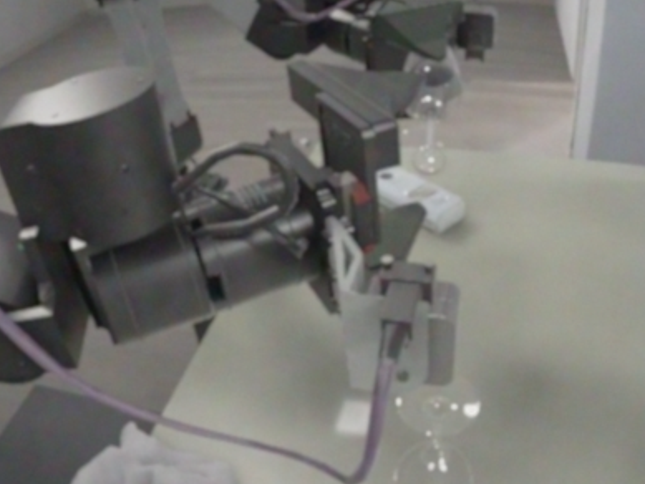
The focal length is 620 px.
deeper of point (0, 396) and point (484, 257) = point (0, 396)
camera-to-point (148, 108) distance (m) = 0.236
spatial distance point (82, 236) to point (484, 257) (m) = 0.611
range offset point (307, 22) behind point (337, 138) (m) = 0.347
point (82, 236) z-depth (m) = 0.246
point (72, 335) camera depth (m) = 0.274
